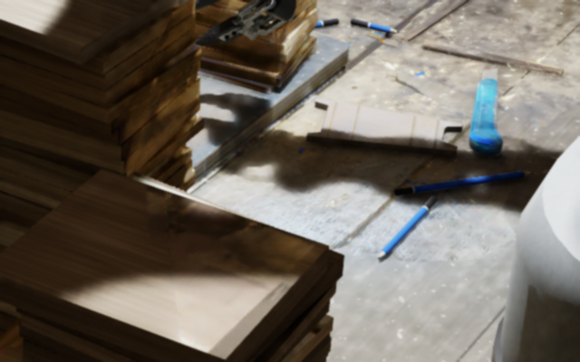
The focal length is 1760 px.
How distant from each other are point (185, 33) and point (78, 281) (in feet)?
0.877

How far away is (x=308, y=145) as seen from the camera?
6.394 ft

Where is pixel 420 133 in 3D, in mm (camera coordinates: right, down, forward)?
(145, -53, 1968)

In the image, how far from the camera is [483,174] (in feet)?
6.295

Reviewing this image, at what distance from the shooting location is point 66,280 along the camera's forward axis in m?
1.057

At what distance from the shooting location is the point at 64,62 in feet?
3.908

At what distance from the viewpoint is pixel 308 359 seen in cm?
114.4

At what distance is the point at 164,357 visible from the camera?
1.023 m

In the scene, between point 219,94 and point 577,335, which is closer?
point 577,335

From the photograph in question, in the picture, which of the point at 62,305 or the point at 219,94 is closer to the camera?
the point at 62,305

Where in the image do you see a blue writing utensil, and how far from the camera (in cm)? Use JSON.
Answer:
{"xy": [381, 254], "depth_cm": 176.5}

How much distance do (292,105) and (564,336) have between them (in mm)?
707

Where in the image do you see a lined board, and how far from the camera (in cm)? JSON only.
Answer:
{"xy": [394, 125], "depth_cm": 198.0}

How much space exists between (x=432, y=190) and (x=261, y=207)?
0.188 m

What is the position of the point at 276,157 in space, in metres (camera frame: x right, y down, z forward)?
(-0.014, -0.026, 1.924)

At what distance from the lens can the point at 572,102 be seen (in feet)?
6.776

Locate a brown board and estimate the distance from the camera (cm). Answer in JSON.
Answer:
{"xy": [189, 269], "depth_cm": 107.4}

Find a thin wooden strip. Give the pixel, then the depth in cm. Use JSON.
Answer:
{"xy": [513, 63], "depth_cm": 212.5}

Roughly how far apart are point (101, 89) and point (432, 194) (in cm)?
75.1

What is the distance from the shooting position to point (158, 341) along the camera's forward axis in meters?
1.020

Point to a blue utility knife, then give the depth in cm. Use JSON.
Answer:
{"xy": [489, 135], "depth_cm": 195.9}

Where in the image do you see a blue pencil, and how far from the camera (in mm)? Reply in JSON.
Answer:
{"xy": [499, 177], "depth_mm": 1902}

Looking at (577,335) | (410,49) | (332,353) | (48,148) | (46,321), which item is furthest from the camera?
(410,49)
